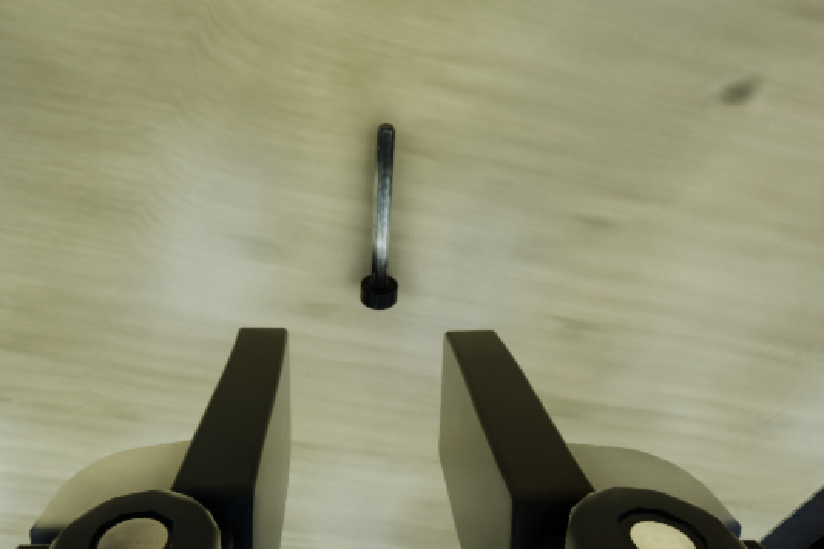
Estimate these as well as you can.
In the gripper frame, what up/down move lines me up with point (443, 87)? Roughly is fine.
4 cm up.
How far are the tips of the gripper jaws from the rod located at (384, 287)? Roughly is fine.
6 cm.
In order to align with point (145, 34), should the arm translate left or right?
Left.
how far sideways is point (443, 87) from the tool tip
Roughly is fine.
2 cm to the right.
